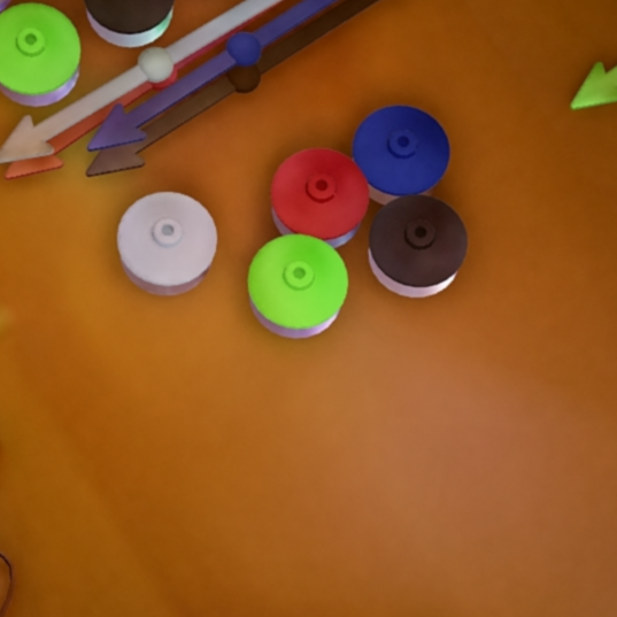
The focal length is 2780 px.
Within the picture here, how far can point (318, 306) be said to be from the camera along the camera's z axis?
677 millimetres

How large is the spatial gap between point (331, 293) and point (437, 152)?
0.047 metres

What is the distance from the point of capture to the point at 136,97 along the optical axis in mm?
705

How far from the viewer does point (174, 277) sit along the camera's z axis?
0.678 meters

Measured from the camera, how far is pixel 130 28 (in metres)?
0.702

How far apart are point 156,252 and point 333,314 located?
46mm

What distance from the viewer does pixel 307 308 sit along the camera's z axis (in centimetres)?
67.7

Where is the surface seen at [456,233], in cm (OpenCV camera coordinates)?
(3.7, -1.8, 68.7)

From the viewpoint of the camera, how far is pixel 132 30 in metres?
0.702

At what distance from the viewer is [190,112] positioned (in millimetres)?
704

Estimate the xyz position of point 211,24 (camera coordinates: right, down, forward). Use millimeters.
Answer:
(-25, -73, 710)

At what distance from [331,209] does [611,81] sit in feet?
0.279

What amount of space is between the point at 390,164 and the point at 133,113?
0.066 metres

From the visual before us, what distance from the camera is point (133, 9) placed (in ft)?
2.305

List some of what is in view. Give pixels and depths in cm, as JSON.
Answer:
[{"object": "dark brown plastic disc", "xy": [410, 223], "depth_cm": 68.4}, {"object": "white plastic disc", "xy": [155, 254], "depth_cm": 67.9}, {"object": "brown arrow stick", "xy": [216, 91], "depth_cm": 70.7}, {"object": "red plastic disc", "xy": [338, 201], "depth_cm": 68.7}, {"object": "white arrow stick", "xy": [152, 70], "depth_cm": 70.3}, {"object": "red arrow stick", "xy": [60, 140], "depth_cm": 69.9}]
